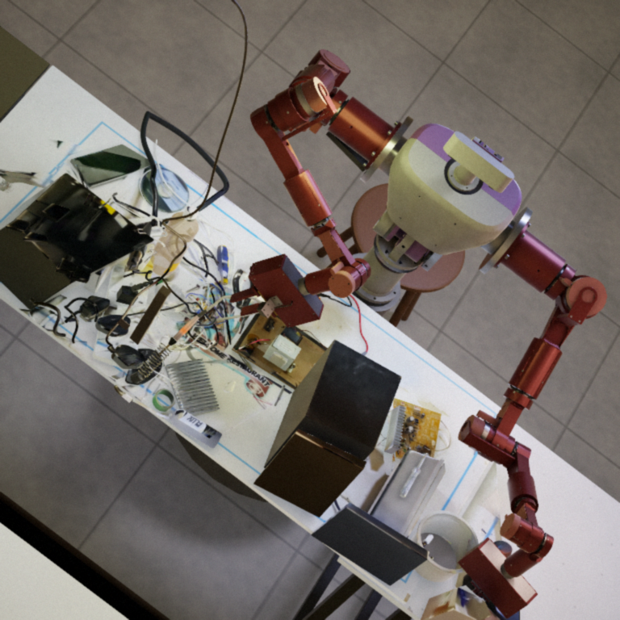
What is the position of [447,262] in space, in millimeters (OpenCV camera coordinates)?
(364, -125, 5205)

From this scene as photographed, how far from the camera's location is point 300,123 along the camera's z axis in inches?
156.00

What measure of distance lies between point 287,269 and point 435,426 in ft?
2.097

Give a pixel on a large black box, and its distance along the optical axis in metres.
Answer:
(299,458), 4.150 metres

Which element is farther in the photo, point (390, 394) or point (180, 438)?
point (180, 438)

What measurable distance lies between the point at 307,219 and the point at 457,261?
1282mm

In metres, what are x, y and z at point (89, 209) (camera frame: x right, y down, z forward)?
(-0.480, -0.219, 4.288)

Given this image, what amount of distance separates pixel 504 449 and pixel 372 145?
2.455 feet

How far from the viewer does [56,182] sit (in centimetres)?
428.2

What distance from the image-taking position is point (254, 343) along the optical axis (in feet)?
14.592

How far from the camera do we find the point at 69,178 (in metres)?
4.304

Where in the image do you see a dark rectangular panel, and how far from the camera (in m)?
(394, 555), 4.202 m

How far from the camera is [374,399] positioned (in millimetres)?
4217

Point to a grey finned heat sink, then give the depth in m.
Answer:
(198, 391), 4.328 m

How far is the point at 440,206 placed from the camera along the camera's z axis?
4243mm

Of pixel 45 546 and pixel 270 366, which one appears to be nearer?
pixel 270 366

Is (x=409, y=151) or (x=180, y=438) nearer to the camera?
(x=409, y=151)

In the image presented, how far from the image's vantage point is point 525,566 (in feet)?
13.563

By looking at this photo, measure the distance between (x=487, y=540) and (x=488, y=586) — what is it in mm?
102

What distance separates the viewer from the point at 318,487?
13.803 ft
